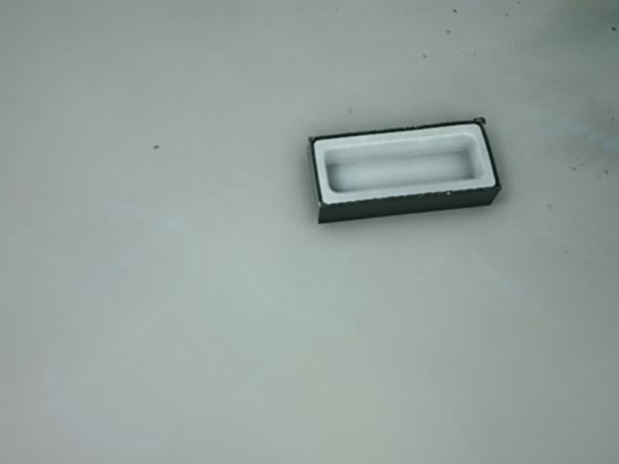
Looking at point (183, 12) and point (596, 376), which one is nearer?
point (596, 376)

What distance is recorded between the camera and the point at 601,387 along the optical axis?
321mm

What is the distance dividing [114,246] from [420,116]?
0.677ft

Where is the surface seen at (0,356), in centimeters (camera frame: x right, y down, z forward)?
(-16.3, 6.6, 31.7)

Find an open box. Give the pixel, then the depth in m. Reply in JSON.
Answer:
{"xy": [375, 157], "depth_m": 0.367}

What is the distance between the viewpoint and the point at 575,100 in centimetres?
39.8

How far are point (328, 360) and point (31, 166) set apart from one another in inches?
8.39

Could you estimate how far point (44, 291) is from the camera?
1.091 feet

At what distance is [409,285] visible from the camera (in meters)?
0.341

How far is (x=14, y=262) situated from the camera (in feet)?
1.111

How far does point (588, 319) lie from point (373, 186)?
14.3cm

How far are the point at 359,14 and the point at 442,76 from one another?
2.98 inches

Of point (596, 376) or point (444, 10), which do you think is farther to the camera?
point (444, 10)

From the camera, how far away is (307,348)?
12.77 inches

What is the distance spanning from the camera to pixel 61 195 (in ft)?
1.170

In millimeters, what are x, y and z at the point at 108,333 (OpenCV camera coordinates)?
(-108, 55, 324)

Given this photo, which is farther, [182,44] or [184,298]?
[182,44]

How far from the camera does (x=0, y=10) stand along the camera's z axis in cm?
41.2
